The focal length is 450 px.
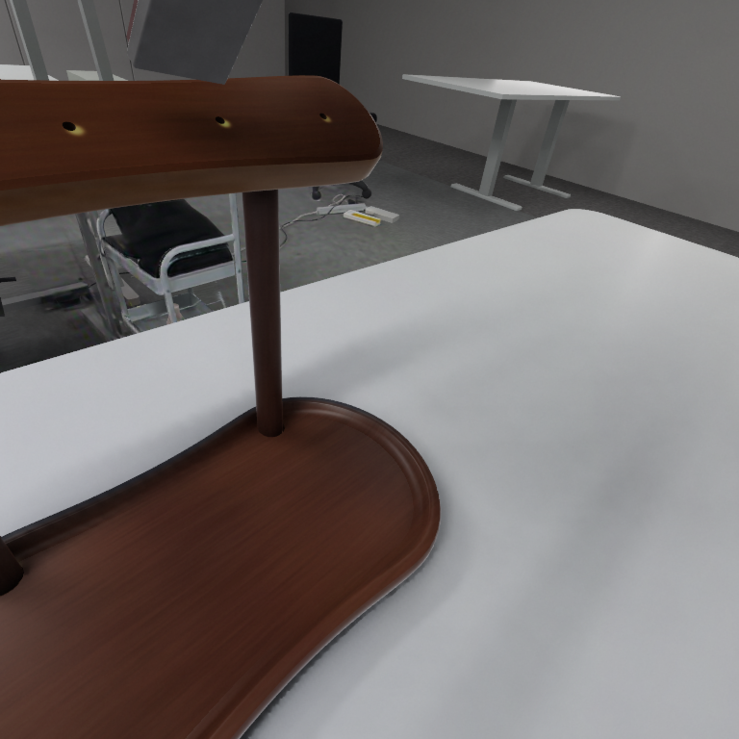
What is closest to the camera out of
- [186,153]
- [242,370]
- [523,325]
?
[186,153]

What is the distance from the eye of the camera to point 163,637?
0.576 feet

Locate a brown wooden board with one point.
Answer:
[315,142]

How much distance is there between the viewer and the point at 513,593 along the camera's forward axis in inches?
8.59

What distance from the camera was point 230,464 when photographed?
0.808 feet

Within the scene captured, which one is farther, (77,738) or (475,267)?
(475,267)

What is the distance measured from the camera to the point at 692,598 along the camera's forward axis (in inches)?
8.89

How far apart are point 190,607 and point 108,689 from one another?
3.5cm

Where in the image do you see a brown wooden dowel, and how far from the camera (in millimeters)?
(269, 337), 224 millimeters

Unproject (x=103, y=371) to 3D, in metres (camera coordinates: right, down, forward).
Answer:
(-0.188, 0.002, 0.316)

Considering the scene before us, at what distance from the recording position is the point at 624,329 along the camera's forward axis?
0.446 meters

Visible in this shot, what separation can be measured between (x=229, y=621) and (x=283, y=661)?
0.097 feet

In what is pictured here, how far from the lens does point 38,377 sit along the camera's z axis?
0.305 meters

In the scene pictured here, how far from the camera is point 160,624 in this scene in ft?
0.587

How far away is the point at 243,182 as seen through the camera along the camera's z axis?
0.158 metres

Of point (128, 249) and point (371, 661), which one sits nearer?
point (371, 661)

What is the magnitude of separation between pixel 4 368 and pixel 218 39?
1.772m

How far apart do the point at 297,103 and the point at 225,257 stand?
1265mm

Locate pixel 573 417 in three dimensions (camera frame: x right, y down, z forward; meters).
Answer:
(0.150, 0.035, 0.329)
